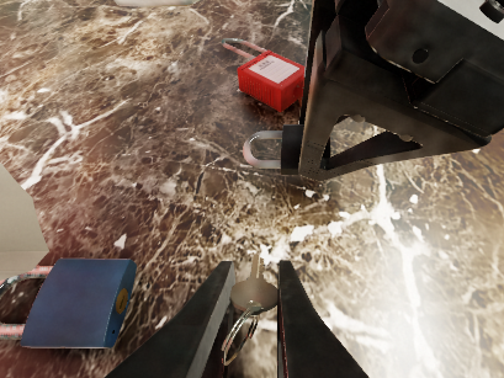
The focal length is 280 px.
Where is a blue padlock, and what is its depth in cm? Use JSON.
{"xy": [77, 291], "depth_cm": 12.3}
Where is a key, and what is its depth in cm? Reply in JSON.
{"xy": [264, 302], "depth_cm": 9.1}
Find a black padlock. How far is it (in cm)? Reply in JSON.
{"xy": [290, 134], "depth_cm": 16.1}
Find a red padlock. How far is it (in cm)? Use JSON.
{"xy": [269, 72], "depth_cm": 21.3}
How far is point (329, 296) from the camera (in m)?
0.141
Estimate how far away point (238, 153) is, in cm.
19.3
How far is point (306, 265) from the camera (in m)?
0.150
